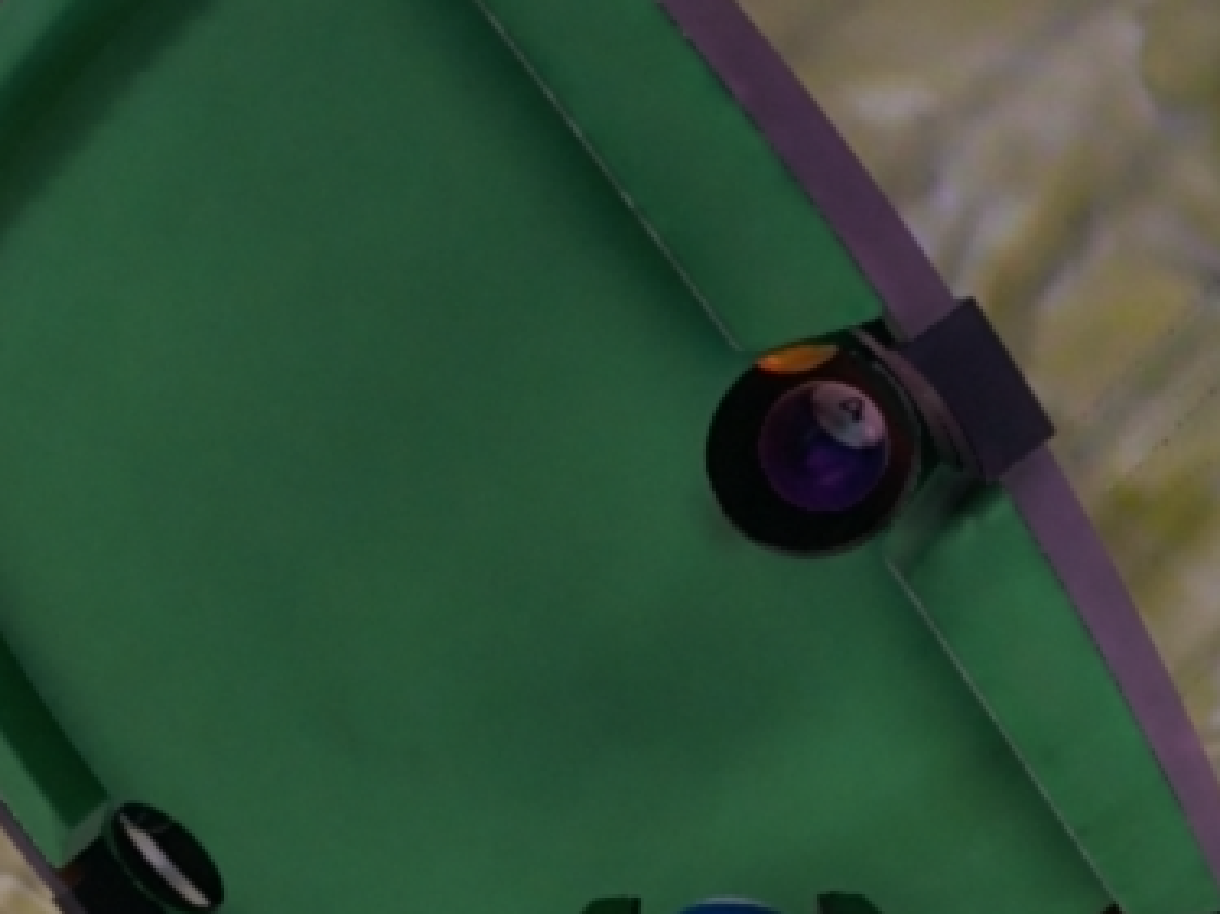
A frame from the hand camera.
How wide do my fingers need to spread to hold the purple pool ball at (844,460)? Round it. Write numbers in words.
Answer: One inch
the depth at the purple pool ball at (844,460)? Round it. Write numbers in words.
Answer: Five inches
